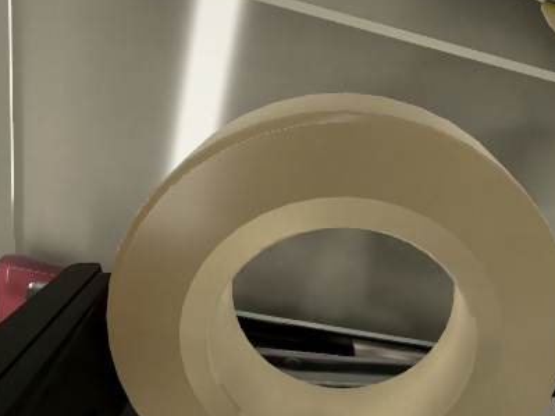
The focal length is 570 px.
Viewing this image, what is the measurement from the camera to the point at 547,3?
7.7 centimetres

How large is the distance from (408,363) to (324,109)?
62mm

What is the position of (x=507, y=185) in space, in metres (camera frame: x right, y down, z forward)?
(0.021, -0.002, 0.051)

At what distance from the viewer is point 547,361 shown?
57mm

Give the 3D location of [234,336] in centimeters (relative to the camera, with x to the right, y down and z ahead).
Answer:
(-0.5, 1.6, 7.0)

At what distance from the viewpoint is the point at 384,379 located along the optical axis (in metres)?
0.09

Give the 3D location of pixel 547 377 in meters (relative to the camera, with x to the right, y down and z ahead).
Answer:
(0.030, 0.019, 0.057)

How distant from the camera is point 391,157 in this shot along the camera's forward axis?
0.05 meters

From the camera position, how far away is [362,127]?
0.05m

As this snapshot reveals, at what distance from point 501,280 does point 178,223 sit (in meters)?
0.03

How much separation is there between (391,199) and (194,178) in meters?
0.02

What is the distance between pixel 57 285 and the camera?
0.06m

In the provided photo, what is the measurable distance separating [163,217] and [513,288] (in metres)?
0.04

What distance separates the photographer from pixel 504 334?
56 millimetres

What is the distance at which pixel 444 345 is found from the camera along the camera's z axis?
0.224 ft

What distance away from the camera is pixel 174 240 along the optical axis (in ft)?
0.19
